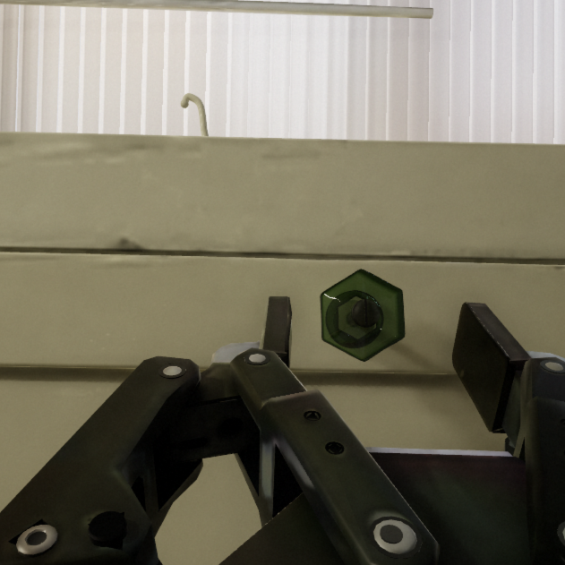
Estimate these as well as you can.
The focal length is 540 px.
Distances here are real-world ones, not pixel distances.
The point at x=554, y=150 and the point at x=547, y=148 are 0.3 cm apart.
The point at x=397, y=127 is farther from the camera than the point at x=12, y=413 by 35.9 cm.
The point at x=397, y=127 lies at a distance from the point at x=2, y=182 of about 43.5 cm.
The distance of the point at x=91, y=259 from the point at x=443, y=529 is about 16.2 cm.
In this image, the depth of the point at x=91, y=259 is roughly 20.1 cm.
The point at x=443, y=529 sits 7.8 cm from the camera.
